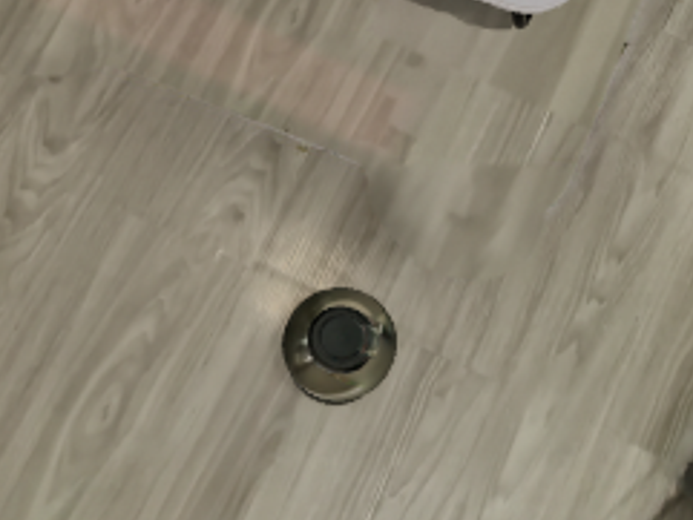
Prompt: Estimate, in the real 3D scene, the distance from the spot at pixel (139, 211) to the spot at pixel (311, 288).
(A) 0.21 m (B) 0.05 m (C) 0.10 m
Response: (A) 0.21 m

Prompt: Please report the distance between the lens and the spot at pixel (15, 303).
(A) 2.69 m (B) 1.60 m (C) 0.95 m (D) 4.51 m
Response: (B) 1.60 m

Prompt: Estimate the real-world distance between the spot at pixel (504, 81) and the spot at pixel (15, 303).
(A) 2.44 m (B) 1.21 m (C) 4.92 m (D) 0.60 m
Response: (D) 0.60 m

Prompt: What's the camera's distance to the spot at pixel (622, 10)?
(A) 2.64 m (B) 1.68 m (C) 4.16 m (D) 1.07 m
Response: (B) 1.68 m

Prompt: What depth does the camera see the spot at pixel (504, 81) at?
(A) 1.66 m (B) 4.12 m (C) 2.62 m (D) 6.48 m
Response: (A) 1.66 m

